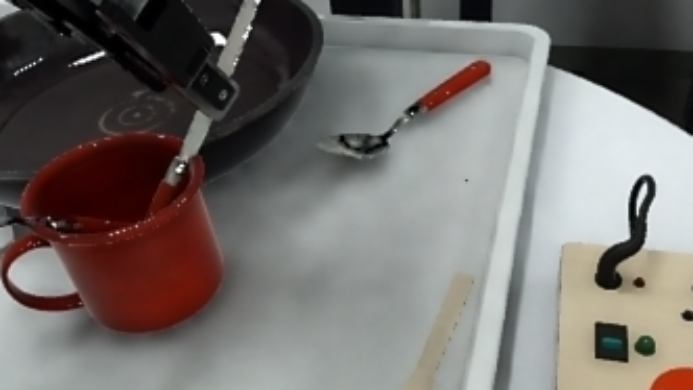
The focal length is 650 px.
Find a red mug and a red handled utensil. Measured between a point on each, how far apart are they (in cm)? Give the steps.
Red mug: pixel (163, 288), depth: about 34.4 cm
Red handled utensil: pixel (479, 67), depth: about 54.2 cm
Offset in the image plane: about 25.6 cm
Depth offset = 54.2 - 34.4 = 19.8 cm
Distance = sqrt(offset in the image plane^2 + depth offset^2) = sqrt(25.6^2 + 19.8^2) = 32.4 cm
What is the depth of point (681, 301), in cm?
32.9
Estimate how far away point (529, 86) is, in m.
0.487
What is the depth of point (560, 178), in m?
0.454
